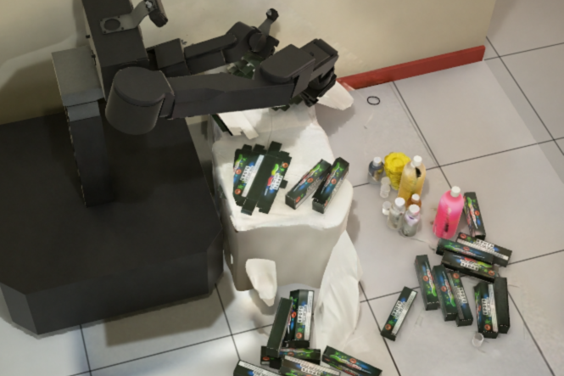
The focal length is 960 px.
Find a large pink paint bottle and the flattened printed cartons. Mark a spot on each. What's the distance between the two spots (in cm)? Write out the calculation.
Large pink paint bottle: pixel (443, 230), depth ≈ 284.4 cm
Flattened printed cartons: pixel (255, 176), depth ≈ 263.8 cm
Offset across the image ≈ 57.9 cm
Depth offset = 284.4 − 263.8 = 20.6 cm
Straight-line distance = √(offset across the image² + depth offset²) = √(57.9² + 20.6²) = 61.5 cm
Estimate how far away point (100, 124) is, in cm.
241.6
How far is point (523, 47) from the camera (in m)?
3.404
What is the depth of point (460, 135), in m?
3.142
